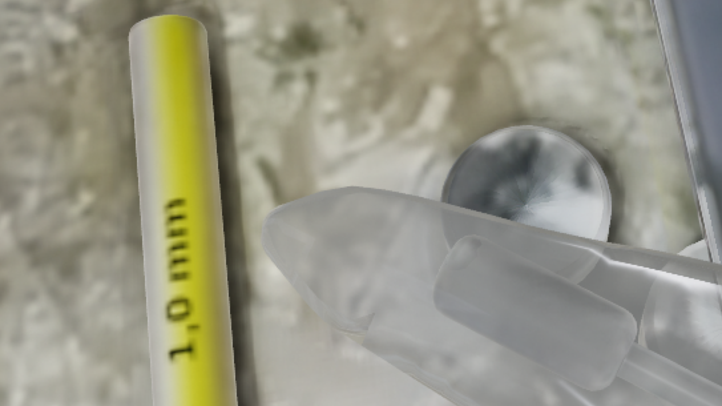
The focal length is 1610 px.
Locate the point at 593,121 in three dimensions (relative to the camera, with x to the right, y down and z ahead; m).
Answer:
(0.042, -0.015, 0.293)

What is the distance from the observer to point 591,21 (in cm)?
29.8

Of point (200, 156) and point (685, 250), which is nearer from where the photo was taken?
point (685, 250)

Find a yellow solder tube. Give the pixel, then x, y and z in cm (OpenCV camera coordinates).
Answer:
(169, 79), at (-3.4, -2.2, 28.8)

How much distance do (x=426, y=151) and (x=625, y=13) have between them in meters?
0.045

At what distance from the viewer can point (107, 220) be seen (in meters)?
0.298

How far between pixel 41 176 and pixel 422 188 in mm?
71

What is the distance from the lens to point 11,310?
295 millimetres

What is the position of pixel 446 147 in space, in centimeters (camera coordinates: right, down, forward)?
(1.6, -1.0, 29.4)

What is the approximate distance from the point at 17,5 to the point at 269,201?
2.54 inches

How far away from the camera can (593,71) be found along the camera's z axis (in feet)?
0.969

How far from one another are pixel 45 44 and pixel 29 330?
0.183ft

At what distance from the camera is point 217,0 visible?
1.010ft

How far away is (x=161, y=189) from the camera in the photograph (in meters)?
0.282

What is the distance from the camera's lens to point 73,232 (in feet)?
0.977

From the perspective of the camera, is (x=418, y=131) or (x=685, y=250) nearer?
(x=685, y=250)

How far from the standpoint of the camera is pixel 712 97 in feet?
0.864
